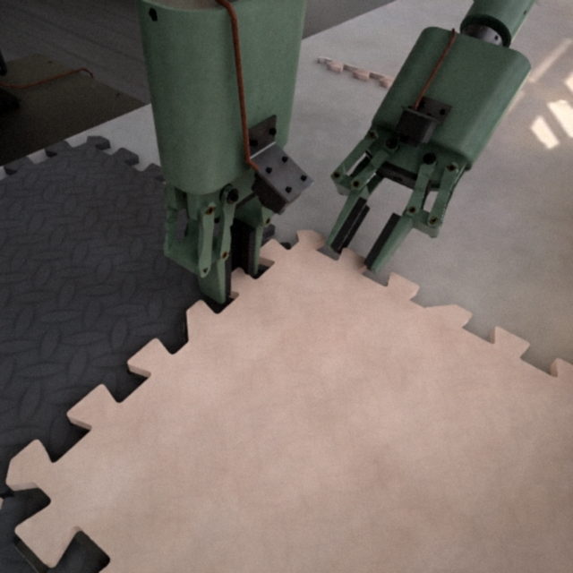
The difference in camera distance, the point at (x=27, y=63) minus the point at (x=182, y=297), is 66.5 cm.
The difference in camera distance, the pink foam edge strip at pixel (x=341, y=65) minus the point at (x=541, y=525), is 48.2 cm.
The difference in camera distance, the point at (x=456, y=44) minus the point at (x=56, y=543), is 15.0 cm.
The camera is separated from the point at (x=525, y=400) by 31.2 cm.
The segment joining the point at (x=182, y=297) and the pink foam edge strip at pixel (x=341, y=65) has a length of 55.3 cm.
The point at (x=564, y=543) appears at a camera distance of 25.1 cm.
A string stretched from the point at (x=56, y=543) to the point at (x=564, y=543) would measure 27.1 cm.
